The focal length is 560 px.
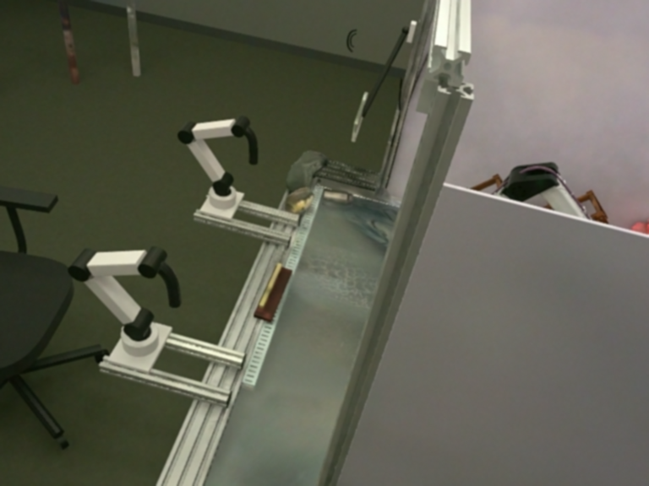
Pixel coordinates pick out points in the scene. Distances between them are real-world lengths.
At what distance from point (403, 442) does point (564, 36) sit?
4.230ft

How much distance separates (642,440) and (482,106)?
125.9 centimetres

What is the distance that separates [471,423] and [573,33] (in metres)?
1.270

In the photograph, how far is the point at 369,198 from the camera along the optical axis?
196.9cm

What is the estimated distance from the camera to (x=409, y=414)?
0.728 metres

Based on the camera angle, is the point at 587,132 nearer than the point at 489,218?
No

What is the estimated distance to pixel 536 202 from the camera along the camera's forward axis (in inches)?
74.86

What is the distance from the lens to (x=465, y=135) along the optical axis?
70.95 inches

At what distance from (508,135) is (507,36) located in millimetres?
314

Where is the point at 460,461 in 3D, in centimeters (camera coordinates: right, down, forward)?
(18.9, 30.3, 77.0)

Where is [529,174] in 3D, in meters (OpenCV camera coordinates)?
(0.548, -0.184, 1.488)

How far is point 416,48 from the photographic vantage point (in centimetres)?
162.8

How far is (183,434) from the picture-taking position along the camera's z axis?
3.997 ft

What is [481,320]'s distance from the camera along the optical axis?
0.596 meters

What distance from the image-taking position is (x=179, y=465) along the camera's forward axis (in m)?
1.165

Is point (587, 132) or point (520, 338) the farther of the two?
point (587, 132)
